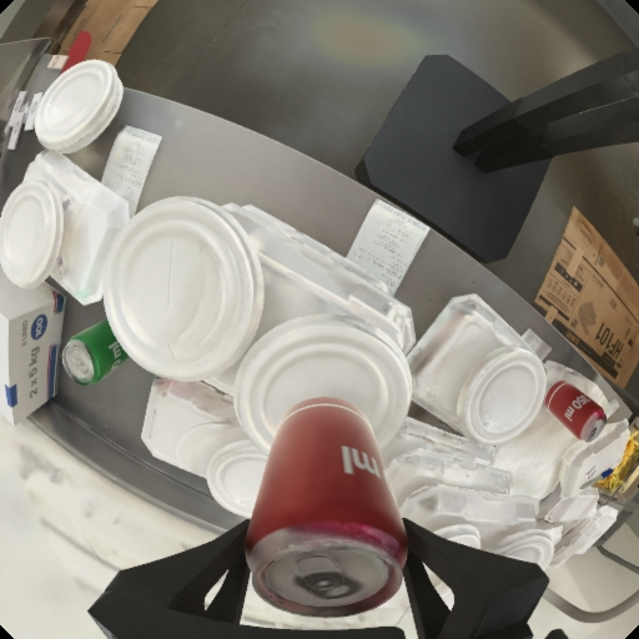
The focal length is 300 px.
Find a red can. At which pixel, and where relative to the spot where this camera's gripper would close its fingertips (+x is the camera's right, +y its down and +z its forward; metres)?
(340, 537), offset (0.003, -0.027, -0.034)

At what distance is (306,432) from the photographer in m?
0.143

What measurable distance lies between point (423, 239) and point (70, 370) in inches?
18.88

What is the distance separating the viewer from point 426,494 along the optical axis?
270mm

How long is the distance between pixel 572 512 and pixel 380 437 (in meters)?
0.763

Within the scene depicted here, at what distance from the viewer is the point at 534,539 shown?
222mm

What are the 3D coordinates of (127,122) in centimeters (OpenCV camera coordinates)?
(-27.1, -27.8, 30.8)

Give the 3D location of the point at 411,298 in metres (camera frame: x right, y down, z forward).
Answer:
(0.122, -0.027, 0.392)

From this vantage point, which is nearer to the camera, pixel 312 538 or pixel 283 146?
pixel 312 538

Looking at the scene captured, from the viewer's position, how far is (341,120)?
1013 millimetres

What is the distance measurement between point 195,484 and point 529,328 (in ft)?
2.131

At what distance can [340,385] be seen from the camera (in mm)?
217

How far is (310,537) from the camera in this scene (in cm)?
8.0

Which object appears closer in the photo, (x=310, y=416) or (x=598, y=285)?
(x=310, y=416)

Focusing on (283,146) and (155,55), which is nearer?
(283,146)

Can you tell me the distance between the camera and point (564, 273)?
1189mm

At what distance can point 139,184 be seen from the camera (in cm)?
33.5

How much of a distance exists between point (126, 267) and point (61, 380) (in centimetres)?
43.8
